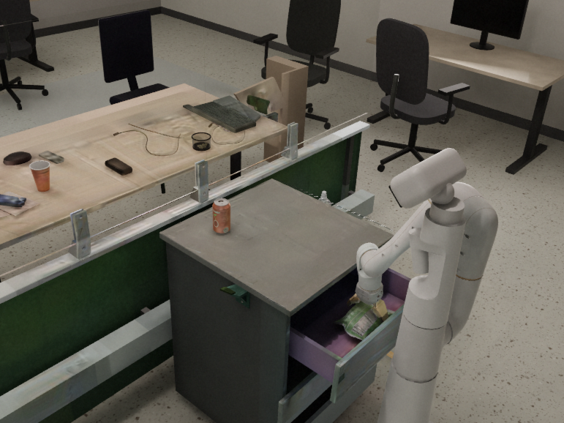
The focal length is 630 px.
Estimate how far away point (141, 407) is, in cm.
271.9
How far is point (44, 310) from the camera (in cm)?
226.9
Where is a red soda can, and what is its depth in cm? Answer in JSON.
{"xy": [222, 225], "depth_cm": 232.7}
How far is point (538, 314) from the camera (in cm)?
339.3
